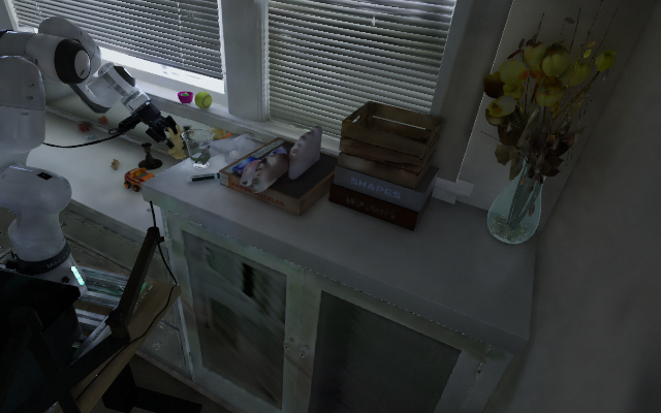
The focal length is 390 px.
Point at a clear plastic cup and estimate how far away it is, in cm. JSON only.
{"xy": [201, 147], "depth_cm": 122.3}
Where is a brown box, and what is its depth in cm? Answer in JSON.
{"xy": [362, 199], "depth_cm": 112.8}
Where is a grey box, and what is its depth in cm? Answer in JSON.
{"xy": [415, 197], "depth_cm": 105.4}
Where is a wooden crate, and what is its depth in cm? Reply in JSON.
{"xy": [369, 139], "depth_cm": 104.2}
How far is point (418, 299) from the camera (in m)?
0.908
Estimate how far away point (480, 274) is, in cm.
97.9
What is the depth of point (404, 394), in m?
1.163
